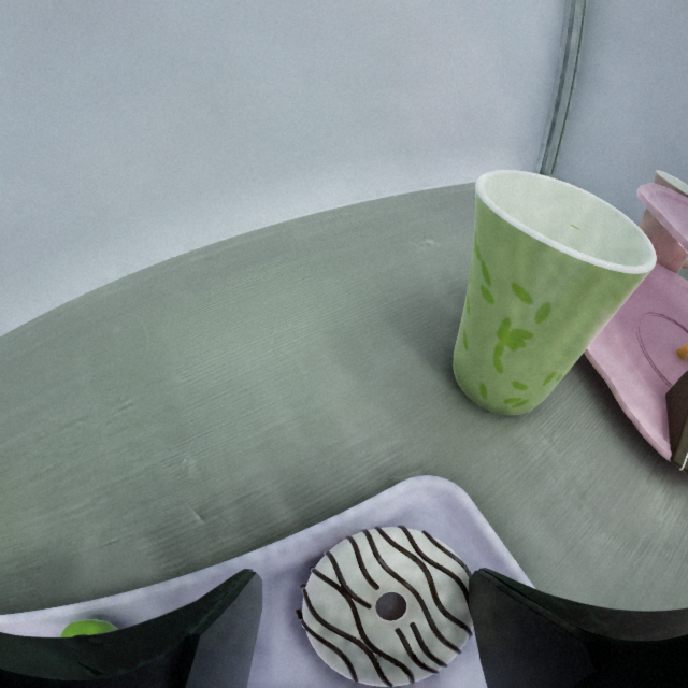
Prompt: Give me the range from the camera to the spot at pixel <463, 462>. Report lengths in inches.
Response: 7

Prompt: Can you tell me which is farther away, the green mug at <522, 317> or the spot at pixel <386, 402>?
Response: spot at pixel <386, 402>

Prompt: Calculate the distance from the spot at pixel <463, 462> to the spot at pixel <539, 342>. Report lengths in inches.
Response: 3

Prompt: depth of the spot at pixel <129, 405>
Report lengths in inches.
Response: 7

Prompt: Now find how far the spot at pixel <157, 544> is from the green mug at <522, 317>. Report lengths in inches.
Response: 8

Prompt: Where along the depth axis is the spot at pixel <26, 492>, counting from the camera? Report lengths in inches.
Response: 5

Prompt: From this vantage point, how far off is the spot at pixel <539, 342>? Report lengths in inches.
Response: 5

Prompt: Camera-to-spot at pixel <157, 544> range? Report lengths in inches.
Response: 5

